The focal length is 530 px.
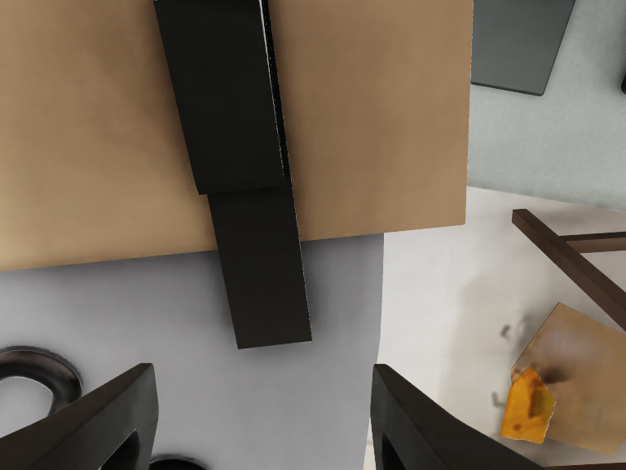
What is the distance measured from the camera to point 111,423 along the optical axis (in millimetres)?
89

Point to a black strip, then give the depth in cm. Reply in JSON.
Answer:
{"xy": [228, 123], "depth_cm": 13.6}

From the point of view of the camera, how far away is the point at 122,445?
0.338 feet

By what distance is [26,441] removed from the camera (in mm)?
71

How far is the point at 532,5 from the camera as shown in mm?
633

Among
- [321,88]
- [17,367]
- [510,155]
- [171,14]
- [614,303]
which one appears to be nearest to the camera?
[171,14]

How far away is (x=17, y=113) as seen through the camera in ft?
0.464

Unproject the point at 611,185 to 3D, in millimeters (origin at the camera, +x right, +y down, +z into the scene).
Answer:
(399, -66, 730)

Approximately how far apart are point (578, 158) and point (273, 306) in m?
0.668

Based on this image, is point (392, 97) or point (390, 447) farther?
point (392, 97)

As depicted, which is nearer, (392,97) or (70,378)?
(392,97)

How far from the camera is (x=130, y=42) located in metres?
0.136

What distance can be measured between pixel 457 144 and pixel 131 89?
0.090 metres

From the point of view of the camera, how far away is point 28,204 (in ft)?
0.496

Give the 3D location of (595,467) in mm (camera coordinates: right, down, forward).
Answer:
(520, 427, 1003)

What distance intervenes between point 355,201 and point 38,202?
0.301ft

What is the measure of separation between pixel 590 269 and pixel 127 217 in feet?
2.319

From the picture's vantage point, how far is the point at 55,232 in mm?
155
